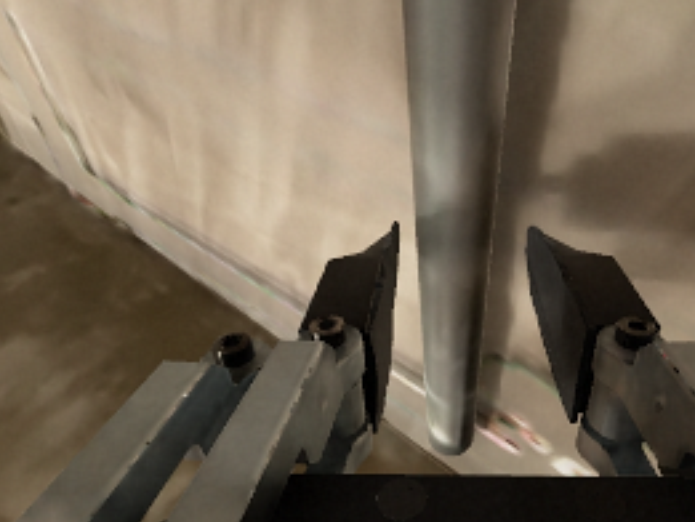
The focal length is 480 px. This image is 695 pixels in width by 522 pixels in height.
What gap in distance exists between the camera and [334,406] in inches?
2.55

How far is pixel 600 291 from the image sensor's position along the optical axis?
0.253 feet

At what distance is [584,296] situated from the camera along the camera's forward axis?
76mm

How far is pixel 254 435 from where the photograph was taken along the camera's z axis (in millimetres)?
47

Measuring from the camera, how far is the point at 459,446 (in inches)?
7.87

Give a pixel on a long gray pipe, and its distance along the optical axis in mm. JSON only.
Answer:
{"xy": [443, 30], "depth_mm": 90}

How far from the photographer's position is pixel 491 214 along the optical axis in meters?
0.12

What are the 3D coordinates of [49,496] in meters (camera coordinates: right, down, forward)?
(-0.025, 0.021, 0.044)

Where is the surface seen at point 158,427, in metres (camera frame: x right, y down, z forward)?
(-0.018, 0.017, 0.050)

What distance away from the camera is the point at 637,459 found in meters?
0.06

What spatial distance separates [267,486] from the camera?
0.04 metres
